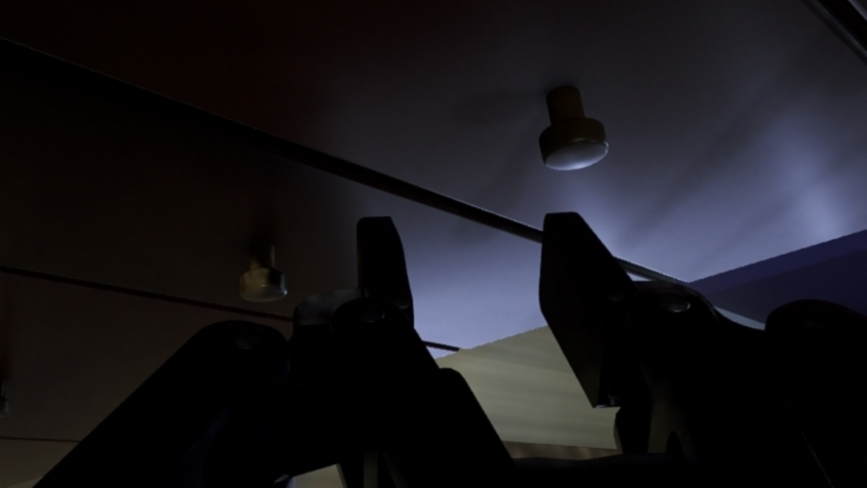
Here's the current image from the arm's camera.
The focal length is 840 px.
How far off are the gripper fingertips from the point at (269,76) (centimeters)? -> 5.8
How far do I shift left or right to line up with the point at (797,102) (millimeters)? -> 92 right
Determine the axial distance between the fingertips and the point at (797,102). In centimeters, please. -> 4.7
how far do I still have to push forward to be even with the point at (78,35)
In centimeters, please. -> 1.4
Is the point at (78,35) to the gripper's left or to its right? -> left
